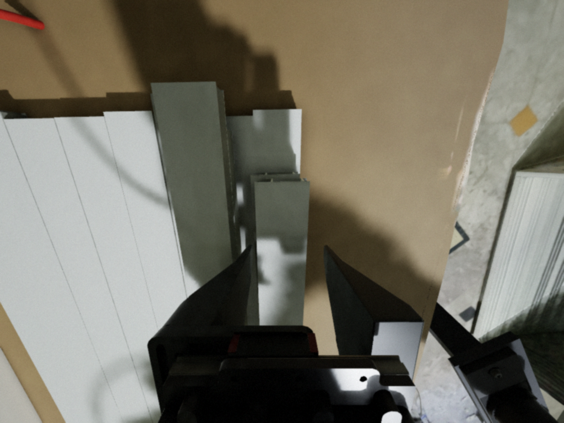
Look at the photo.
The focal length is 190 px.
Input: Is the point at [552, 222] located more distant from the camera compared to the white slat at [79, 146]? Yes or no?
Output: Yes.
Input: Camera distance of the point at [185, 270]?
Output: 0.165 meters.
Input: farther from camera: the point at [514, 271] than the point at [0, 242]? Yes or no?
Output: Yes.
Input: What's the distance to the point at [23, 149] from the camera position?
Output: 0.169 meters.
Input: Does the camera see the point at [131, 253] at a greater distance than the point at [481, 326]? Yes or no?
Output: No.
